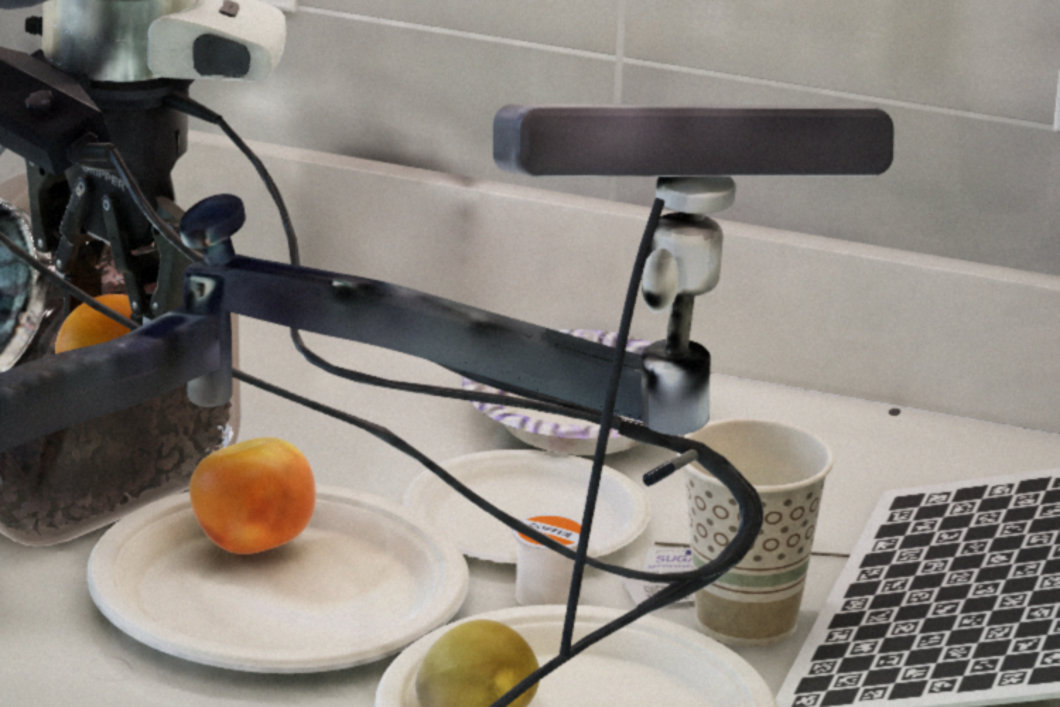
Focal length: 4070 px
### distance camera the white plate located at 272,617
236 cm

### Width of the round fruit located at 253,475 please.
7 cm

